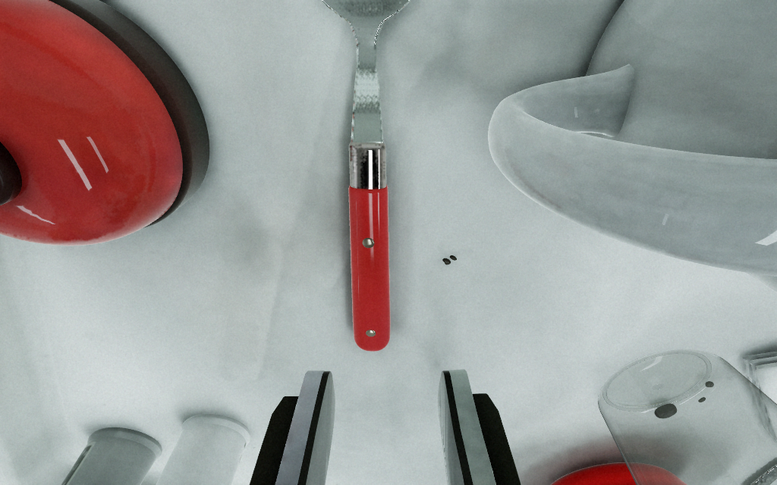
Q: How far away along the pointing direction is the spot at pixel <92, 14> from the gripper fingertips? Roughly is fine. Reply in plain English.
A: 4 cm more.
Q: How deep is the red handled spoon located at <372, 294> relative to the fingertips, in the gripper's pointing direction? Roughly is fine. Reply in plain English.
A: That'd be 4 cm.
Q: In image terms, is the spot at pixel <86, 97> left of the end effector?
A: Yes
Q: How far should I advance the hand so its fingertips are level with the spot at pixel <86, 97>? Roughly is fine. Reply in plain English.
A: 2 cm ahead.
